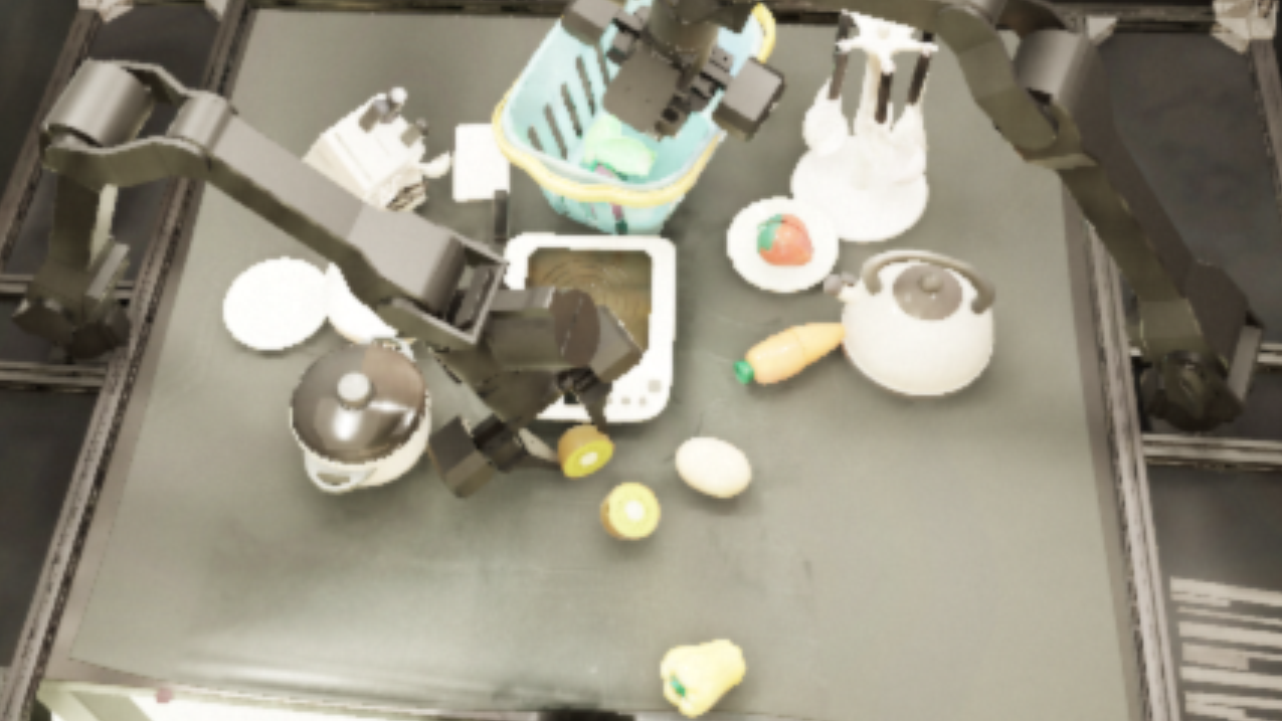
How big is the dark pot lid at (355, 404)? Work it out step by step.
True size: about 11.3 cm
Opposite edges: (310, 450), (406, 354)
Size in pixels = sqrt((406 - 310)^2 + (450 - 354)^2) = 136 px
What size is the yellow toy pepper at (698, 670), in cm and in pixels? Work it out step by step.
True size: about 5.8 cm
Opposite edges: (676, 693), (729, 640)
Size in pixels = sqrt((729 - 676)^2 + (693 - 640)^2) = 75 px
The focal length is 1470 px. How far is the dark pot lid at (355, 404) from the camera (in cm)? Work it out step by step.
Distance from the camera = focal length * true size / size in pixels = 1470 * 11.3 / 136 = 122.1 cm
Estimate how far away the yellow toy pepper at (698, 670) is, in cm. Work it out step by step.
Distance from the camera = focal length * true size / size in pixels = 1470 * 5.8 / 75 = 113.7 cm
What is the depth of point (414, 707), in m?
1.125
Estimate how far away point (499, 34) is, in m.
1.527
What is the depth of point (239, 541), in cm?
121.8
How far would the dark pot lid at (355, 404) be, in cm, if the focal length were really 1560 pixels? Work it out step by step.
Distance from the camera = focal length * true size / size in pixels = 1560 * 11.3 / 136 = 129.6 cm
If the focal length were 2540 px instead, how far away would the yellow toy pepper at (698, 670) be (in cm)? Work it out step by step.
Distance from the camera = focal length * true size / size in pixels = 2540 * 5.8 / 75 = 196.4 cm
